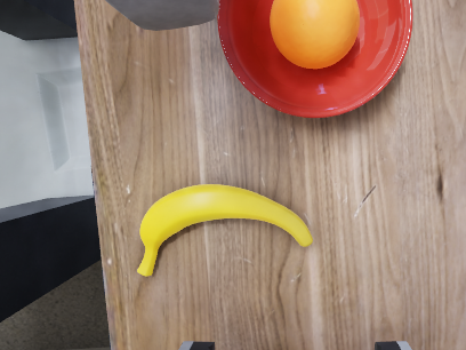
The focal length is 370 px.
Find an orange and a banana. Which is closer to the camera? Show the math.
Orange: at (321, 15), depth ≈ 28.8 cm
Banana: at (154, 231), depth ≈ 35.2 cm
Compare the depths: 28.8 < 35.2
Closer to the camera: orange
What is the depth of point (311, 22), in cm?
29.0
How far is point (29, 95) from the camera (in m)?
0.855
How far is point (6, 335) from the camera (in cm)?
127.6
